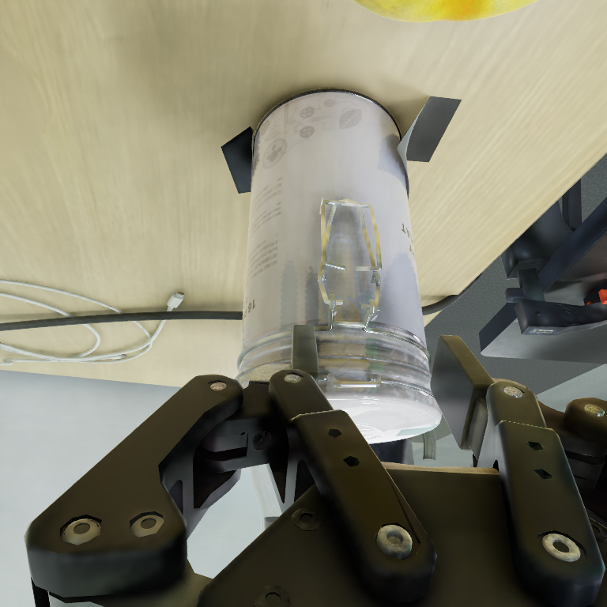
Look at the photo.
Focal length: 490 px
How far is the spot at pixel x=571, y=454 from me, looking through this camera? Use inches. The spot at pixel x=571, y=454 sits about 4.9 in away.
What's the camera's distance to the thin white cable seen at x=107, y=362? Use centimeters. Its depth is about 64.6 cm.
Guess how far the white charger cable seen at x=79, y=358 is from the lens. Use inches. 24.5 in or so.
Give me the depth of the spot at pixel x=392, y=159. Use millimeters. I'd estimate 254 mm.
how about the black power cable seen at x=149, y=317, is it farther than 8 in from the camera Yes.
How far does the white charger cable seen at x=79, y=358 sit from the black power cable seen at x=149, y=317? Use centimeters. 18.8 cm or so.
